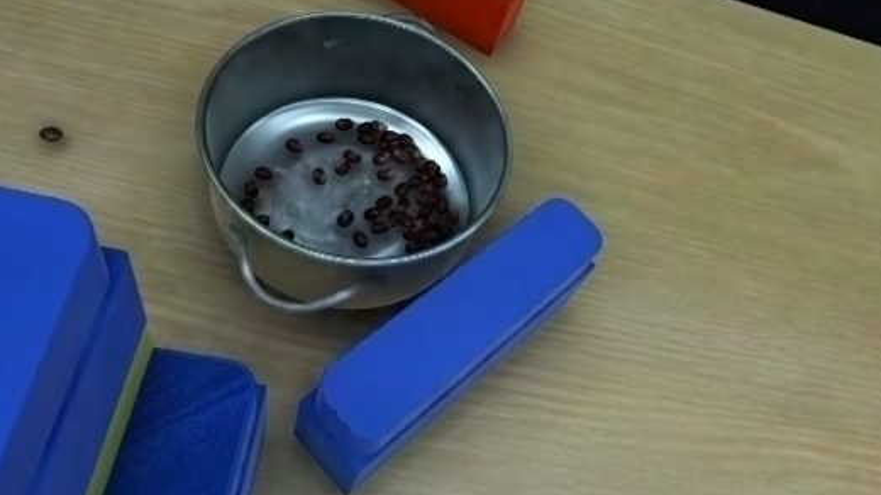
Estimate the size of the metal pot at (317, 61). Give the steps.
Actual size ≈ 12.2 cm
Edges: (210, 194), (506, 117)
Apparent size = √((506 - 210)² + (194 - 117)²) = 306 px
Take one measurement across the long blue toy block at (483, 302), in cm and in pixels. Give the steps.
Actual size ≈ 13.3 cm
Edges: (311, 454), (584, 214)
Apparent size = √((584 - 311)² + (454 - 214)²) = 363 px
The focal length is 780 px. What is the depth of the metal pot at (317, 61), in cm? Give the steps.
Distance = focal length × actual size / apparent size = 780 × 12.2 / 306 = 31.1 cm
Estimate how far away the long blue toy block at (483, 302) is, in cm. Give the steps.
Distance = focal length × actual size / apparent size = 780 × 13.3 / 363 = 28.6 cm
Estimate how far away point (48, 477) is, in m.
0.15
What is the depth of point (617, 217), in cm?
38.3
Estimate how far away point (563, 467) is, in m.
0.31
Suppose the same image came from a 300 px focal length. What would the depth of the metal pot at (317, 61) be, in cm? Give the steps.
Distance = focal length × actual size / apparent size = 300 × 12.2 / 306 = 12.0 cm
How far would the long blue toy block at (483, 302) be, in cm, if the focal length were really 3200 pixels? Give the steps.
Distance = focal length × actual size / apparent size = 3200 × 13.3 / 363 = 117.2 cm
